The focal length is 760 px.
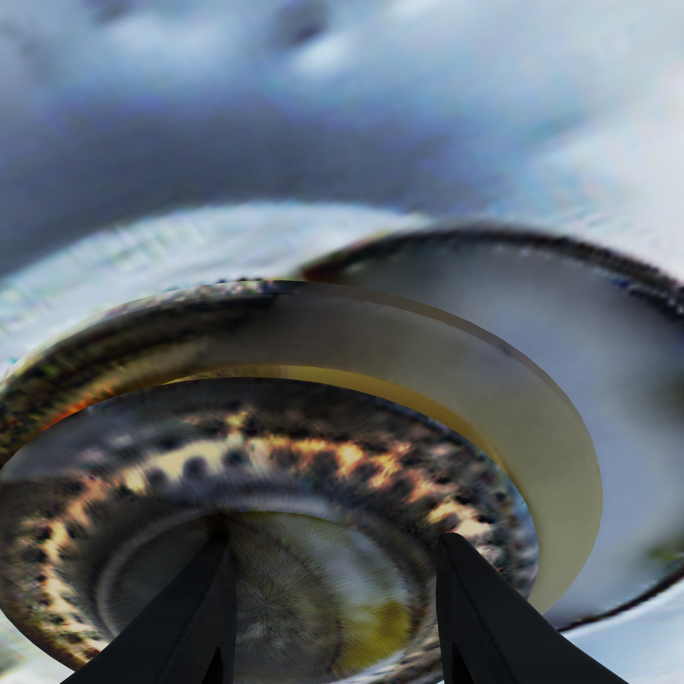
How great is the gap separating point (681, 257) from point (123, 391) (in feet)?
0.228

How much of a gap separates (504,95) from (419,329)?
1.15 inches

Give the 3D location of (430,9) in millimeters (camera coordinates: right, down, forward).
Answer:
(8, -30, 69)

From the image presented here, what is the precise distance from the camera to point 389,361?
96 millimetres

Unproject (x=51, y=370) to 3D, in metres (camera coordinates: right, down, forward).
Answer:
(-0.036, 0.003, 0.094)

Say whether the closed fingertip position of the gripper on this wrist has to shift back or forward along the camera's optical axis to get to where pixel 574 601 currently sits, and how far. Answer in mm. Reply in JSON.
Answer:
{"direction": "forward", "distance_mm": 23}

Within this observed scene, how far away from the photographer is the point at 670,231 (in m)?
0.085

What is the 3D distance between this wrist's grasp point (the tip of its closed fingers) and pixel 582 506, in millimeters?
38

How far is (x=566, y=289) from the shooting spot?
9.2 cm

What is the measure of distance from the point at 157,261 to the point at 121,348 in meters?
0.013

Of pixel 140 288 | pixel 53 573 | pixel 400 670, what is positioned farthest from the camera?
pixel 400 670

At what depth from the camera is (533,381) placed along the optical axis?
98 mm

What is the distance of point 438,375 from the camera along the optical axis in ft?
0.320

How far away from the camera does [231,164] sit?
0.079 meters

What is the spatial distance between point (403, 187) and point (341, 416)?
1.25 inches

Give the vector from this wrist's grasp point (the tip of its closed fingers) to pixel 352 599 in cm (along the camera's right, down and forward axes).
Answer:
(0.3, 0.7, 0.8)

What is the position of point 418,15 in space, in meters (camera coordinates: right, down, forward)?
(0.007, -0.030, 0.069)

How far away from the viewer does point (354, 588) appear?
0.118m

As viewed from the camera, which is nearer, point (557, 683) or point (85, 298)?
point (557, 683)

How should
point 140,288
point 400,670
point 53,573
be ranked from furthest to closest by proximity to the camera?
point 400,670 → point 53,573 → point 140,288

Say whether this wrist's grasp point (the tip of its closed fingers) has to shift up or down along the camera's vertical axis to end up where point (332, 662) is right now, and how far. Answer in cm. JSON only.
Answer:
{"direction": "down", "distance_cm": 2.2}

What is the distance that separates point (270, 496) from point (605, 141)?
2.40 inches

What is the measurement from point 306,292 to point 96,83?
0.103 ft

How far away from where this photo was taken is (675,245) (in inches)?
3.40

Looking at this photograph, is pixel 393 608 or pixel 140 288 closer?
pixel 140 288

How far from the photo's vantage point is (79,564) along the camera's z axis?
0.113m

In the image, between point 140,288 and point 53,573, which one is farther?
point 53,573
